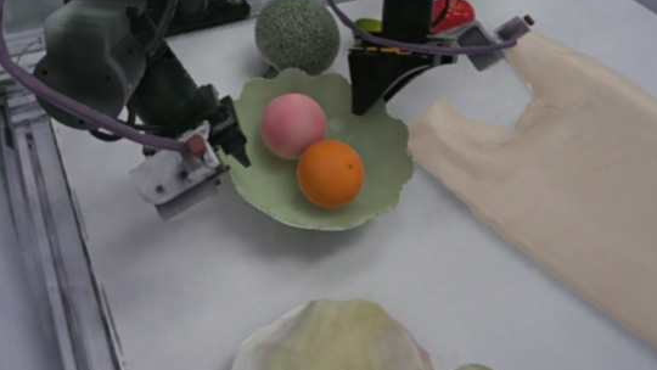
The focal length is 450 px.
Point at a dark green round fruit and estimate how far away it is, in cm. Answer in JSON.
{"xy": [291, 35], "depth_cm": 58.0}
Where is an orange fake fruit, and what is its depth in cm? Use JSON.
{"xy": [325, 167], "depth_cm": 48.2}
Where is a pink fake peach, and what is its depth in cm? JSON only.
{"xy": [284, 134], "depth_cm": 51.5}
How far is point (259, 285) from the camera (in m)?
0.47
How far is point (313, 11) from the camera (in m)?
0.59
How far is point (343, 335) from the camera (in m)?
0.36
